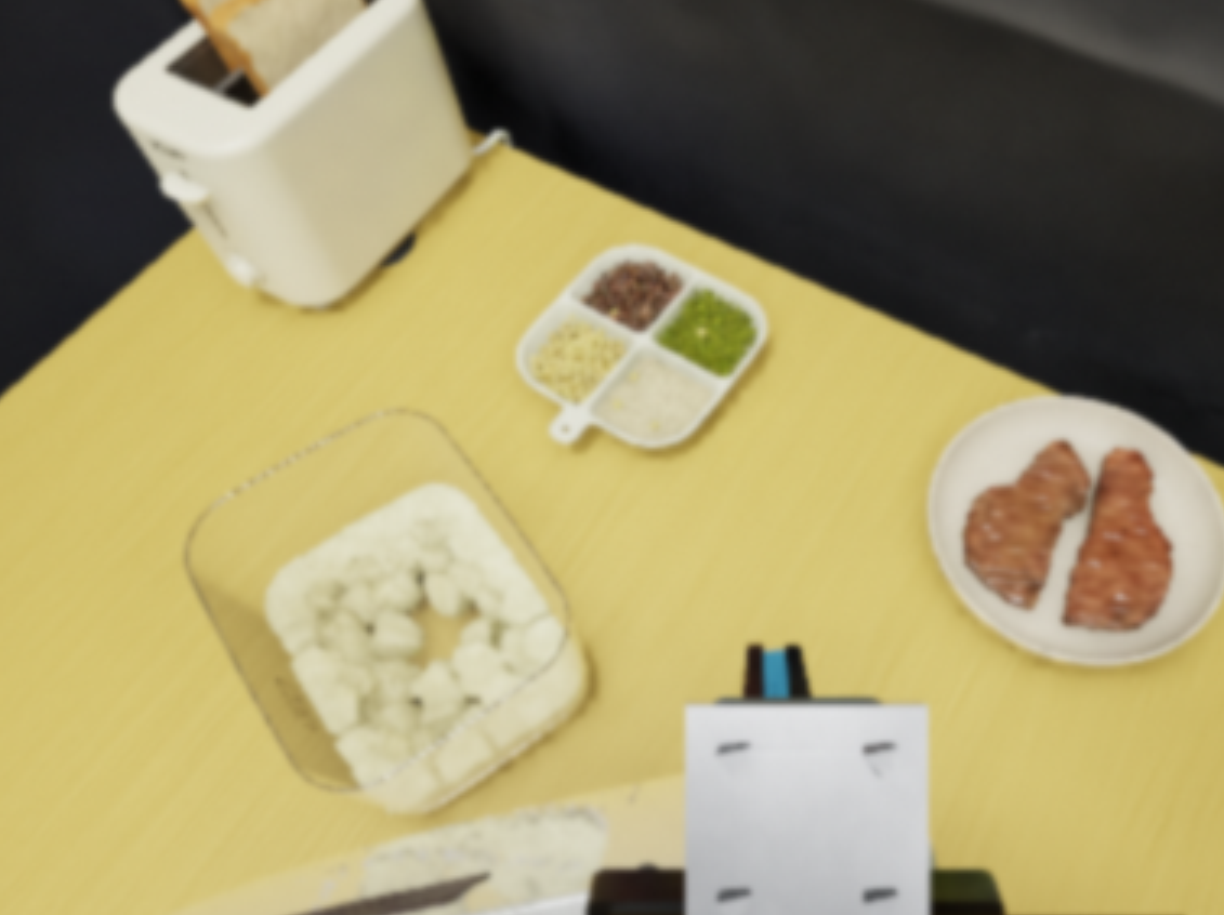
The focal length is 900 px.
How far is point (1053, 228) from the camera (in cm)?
74.3
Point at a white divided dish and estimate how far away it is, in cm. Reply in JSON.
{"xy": [644, 348], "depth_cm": 70.3}
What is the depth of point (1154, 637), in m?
0.610
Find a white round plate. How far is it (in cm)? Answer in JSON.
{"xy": [988, 446], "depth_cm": 67.7}
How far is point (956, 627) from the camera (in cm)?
62.7
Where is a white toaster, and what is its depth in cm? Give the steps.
Position in the image: (374, 115)
Edges: (192, 220), (433, 29)
Size in pixels = sqrt((433 - 192)^2 + (220 - 29)^2) = 308 px
Actual size ≈ 23.2 cm
Distance = focal length * actual size / size in pixels = 900 * 23.2 / 308 = 67.8 cm
